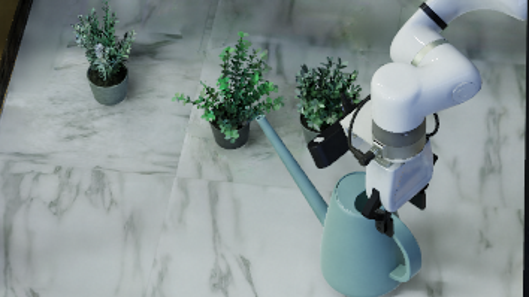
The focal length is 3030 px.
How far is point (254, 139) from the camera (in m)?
4.863
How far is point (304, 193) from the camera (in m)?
4.656
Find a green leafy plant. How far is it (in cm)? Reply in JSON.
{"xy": [232, 126], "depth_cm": 479.9}
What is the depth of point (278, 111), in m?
4.900
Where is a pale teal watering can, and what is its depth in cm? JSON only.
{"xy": [384, 264], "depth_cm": 459.0}
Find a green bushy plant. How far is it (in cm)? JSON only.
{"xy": [329, 105], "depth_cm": 477.5}
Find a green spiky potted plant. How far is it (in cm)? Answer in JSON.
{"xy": [111, 70], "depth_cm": 487.1}
